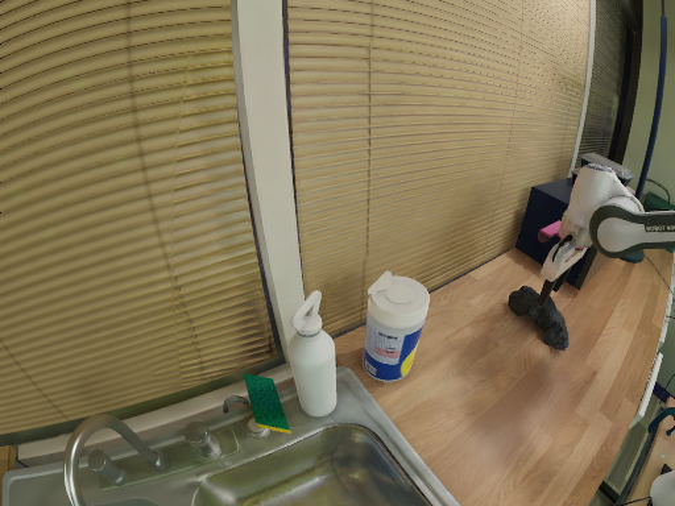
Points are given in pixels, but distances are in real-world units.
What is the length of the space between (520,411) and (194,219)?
27.29 inches

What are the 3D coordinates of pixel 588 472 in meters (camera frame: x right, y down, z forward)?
(0.480, 0.420, 0.353)

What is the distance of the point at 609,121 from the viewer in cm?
124.7

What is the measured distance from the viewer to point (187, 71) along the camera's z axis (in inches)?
12.69

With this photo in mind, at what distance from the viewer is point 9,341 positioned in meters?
0.31

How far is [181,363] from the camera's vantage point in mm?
535

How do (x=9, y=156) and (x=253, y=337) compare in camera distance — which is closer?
(x=9, y=156)

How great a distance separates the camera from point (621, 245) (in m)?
0.38

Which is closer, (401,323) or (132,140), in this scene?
(132,140)

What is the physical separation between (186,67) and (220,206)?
0.681ft

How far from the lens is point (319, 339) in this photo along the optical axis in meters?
0.43

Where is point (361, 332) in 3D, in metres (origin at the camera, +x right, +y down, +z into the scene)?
(0.057, 0.186, 0.712)

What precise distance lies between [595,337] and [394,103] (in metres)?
0.79

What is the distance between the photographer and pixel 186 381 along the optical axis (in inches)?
22.17

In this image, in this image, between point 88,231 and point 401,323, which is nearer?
point 88,231

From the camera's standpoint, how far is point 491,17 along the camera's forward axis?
1.664ft

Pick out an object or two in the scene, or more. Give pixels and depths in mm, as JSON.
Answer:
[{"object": "white bottle", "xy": [311, 390], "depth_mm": 470}, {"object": "dark grey cloth", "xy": [558, 334], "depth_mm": 618}]

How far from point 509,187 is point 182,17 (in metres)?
0.93
